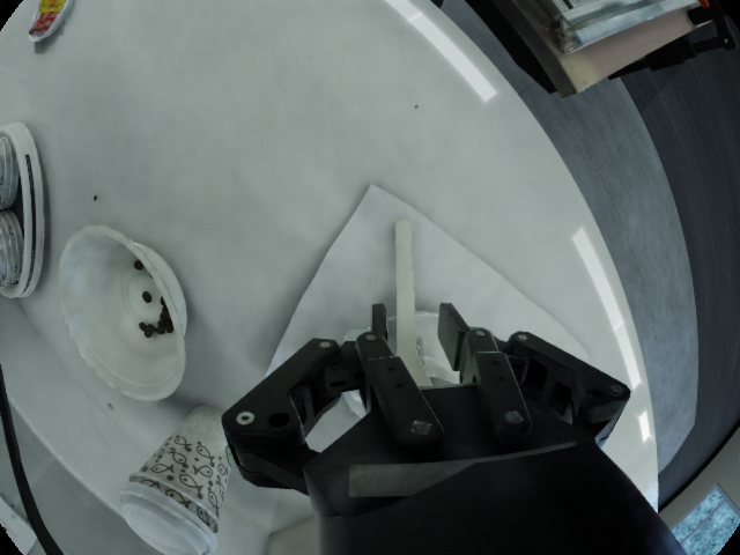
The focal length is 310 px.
Horizontally, the white bowl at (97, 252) is offset from the gripper to the left.
Getting the fingertips onto the point at (132, 282) requires moving 242 millimetres left, 0 millimetres up and 65 millimetres forward.
Moving straight along its axis, the tool tip reaches the level of the cream spoon after 18 millimetres.
Laterally, the white round tray @ (28, 217) lies away from the gripper tips by 385 millimetres left.
